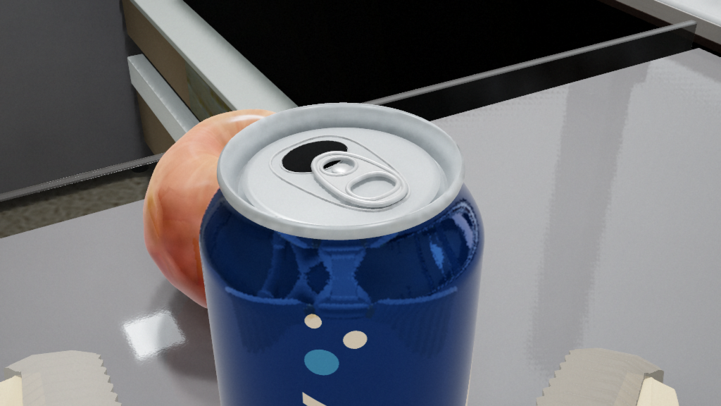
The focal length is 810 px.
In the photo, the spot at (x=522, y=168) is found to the right of the gripper.
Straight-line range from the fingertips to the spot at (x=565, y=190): twenty-two centimetres.
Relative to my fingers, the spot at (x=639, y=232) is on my right.
